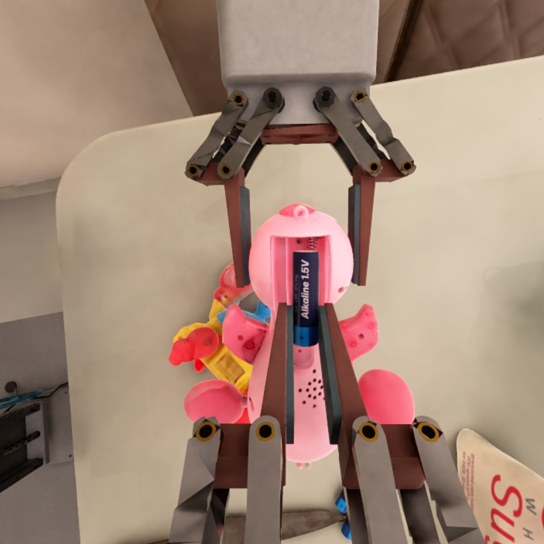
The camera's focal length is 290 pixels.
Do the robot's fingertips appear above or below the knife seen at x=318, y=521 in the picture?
above

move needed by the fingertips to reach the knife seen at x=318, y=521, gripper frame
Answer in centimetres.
right by 2.3; down by 29.7; forward by 0.6

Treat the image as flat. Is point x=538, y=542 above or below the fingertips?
below

